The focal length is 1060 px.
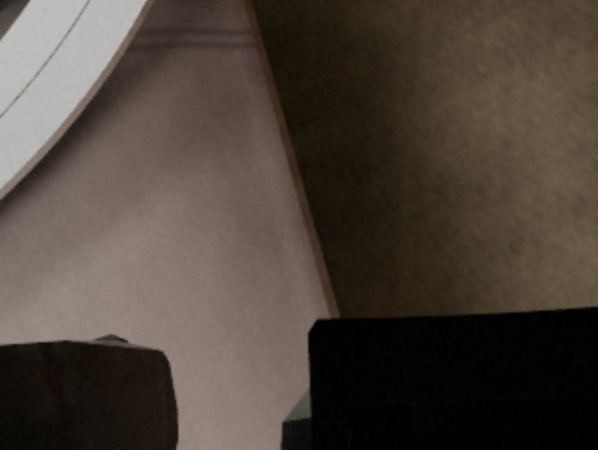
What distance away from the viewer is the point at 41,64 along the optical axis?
11.62 inches

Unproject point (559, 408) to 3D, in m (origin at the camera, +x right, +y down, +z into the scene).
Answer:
(0.012, 0.008, 0.048)

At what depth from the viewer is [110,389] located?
0.266ft

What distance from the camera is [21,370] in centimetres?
6.3

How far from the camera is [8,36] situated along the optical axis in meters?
0.296

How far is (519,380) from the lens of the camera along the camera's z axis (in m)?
0.024

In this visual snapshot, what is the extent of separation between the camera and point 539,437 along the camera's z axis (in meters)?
0.052

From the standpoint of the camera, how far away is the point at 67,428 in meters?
0.072

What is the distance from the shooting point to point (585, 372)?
2.4 centimetres

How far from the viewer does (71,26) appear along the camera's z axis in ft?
0.973
